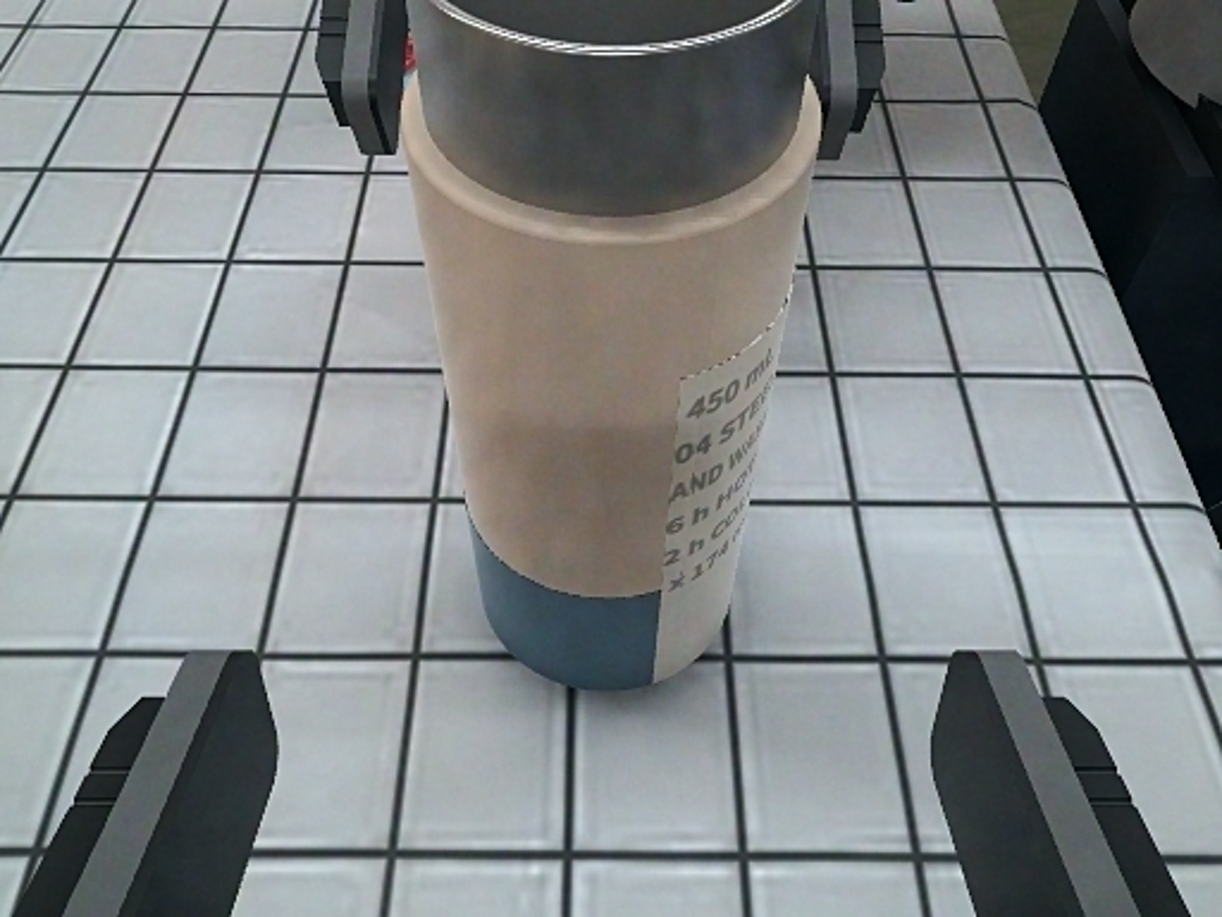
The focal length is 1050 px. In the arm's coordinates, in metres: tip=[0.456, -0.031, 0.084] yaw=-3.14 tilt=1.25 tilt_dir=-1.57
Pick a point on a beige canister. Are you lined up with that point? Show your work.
Beige canister: pixel (571, 259)
Going straight down, the gripper lands at: (602, 899)
Offset right in the image ≈ -0.005 m
Offset up in the image ≈ 0.047 m
Image right, in the arm's axes = (cos(yaw), sin(yaw)) = (cos(-3.14), sin(-3.14)) = (-1.000, -0.002)
Image up, in the arm's axes = (-sin(yaw), cos(yaw)) = (0.002, -1.000)
Move = offset right × image right + offset up × image up = -0.005 × (-1.000, -0.002) + 0.047 × (0.002, -1.000) = (0.005, -0.047) m
New position = tip + move = (0.456, -0.031) + (0.005, -0.047) = (0.461, -0.078) m
Distance to move = √(0.005² + (-0.047)²) = 0.047 m
Lined up (within 0.02 m)? 0.047 ≥ 0.02, so no
